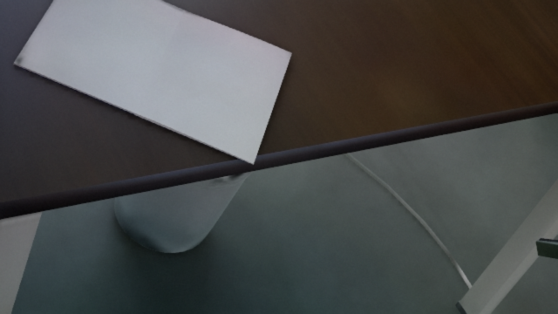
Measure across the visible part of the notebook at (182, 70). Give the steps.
Actual size ≈ 30.3 cm
Edge pixels: (45, 14), (272, 108)
Size in the image = √((272 - 45)² + (108 - 14)²) = 246 px
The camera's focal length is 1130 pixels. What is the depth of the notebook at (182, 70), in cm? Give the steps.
Distance from the camera = focal length · actual size / size in the image = 1130 · 30.3 / 246 = 139.2 cm
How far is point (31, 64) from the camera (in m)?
1.32
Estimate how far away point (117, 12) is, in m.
1.44
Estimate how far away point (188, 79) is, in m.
1.40
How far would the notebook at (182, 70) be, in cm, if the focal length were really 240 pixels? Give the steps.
Distance from the camera = focal length · actual size / size in the image = 240 · 30.3 / 246 = 29.6 cm
